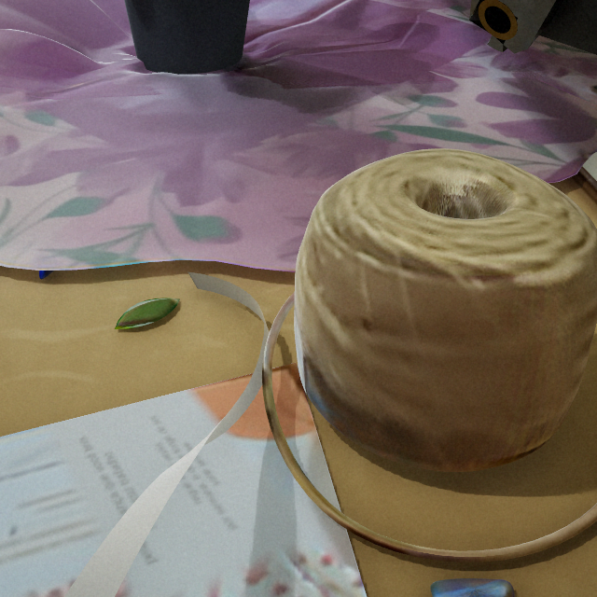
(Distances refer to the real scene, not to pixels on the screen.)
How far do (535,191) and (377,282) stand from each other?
64 millimetres

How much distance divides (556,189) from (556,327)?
5.4cm

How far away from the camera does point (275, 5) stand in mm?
709

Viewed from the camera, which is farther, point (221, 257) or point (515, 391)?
point (221, 257)

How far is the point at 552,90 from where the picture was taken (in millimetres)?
502

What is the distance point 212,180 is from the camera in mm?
384

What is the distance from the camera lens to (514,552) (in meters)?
0.190

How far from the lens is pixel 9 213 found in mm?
356

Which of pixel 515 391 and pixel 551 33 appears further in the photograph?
pixel 515 391

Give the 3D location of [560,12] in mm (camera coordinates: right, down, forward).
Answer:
(33, -36, 81)

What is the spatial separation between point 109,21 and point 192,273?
0.450 m

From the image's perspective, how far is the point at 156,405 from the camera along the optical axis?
0.245 m

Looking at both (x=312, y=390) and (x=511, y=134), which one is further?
(x=511, y=134)

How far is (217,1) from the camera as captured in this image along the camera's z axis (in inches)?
20.96

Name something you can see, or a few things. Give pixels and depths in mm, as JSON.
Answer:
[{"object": "single green leaf", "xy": [132, 318], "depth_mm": 286}, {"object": "loose white ribbon", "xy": [149, 507], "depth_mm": 151}, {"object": "beige twine spool", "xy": [408, 291], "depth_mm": 174}]

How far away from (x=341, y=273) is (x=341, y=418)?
0.179 feet

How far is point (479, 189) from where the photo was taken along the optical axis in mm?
212

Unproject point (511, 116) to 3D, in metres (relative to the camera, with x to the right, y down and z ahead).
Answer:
(0.150, -0.128, 0.459)
